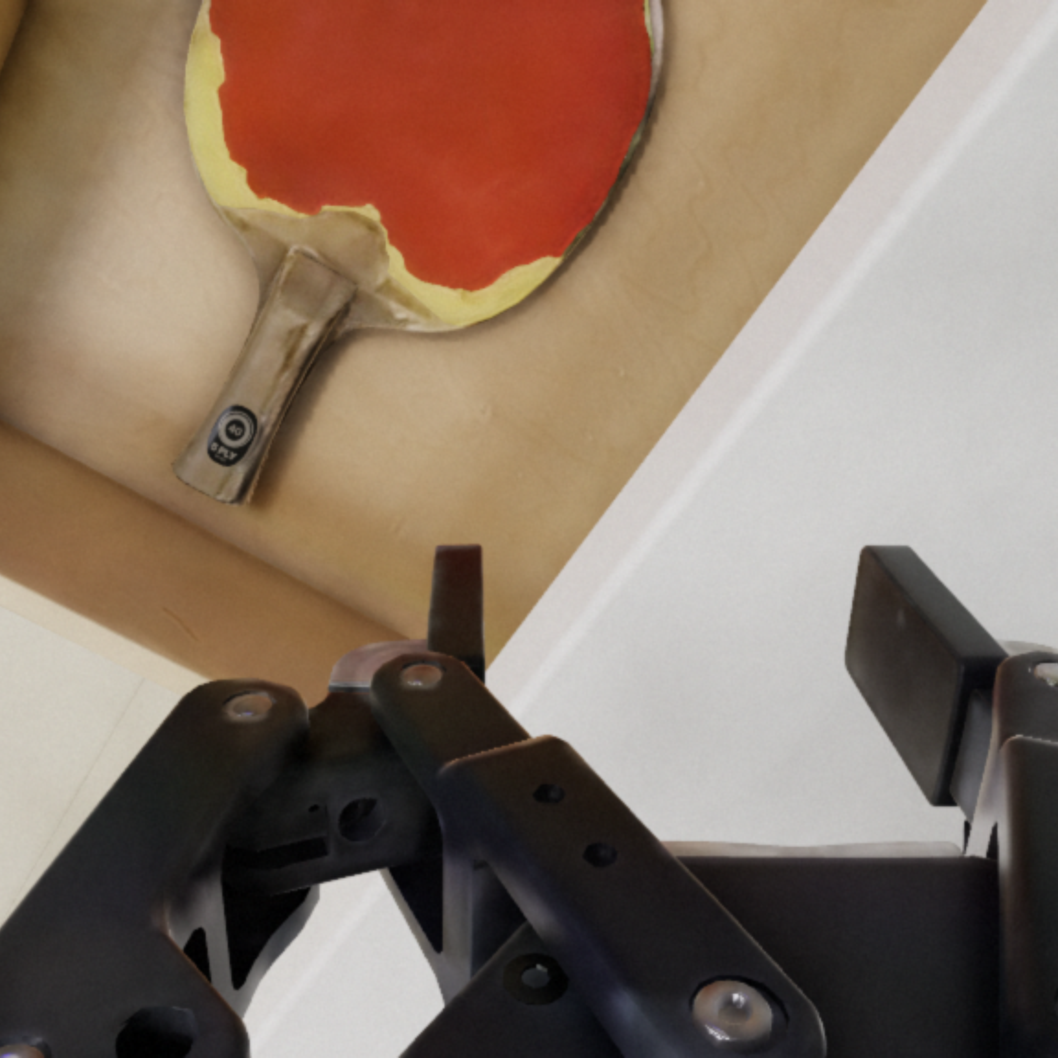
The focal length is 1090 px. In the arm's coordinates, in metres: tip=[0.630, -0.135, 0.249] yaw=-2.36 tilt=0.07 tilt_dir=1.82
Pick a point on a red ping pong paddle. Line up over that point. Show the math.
Red ping pong paddle: pixel (441, 186)
Where the gripper would land: (577, 249)
Gap right in the picture ≈ -0.050 m
Gap up in the picture ≈ 0.024 m
Picture right, in the arm's axes = (cos(yaw), sin(yaw)) = (cos(-2.36), sin(-2.36)) = (-0.710, -0.704)
Picture up, in the arm's axes = (-sin(yaw), cos(yaw)) = (0.704, -0.710)
Move = gap right × picture right + gap up × picture up = -0.050 × (-0.710, -0.704) + 0.024 × (0.704, -0.710) = (0.052, 0.018) m
New position = tip + move = (0.630, -0.135) + (0.052, 0.018) = (0.682, -0.117) m
Length of the move = √(0.052² + 0.018²) = 0.055 m
Lined up to begin with (within 0.02 m)? 0.055 ≥ 0.02, so no
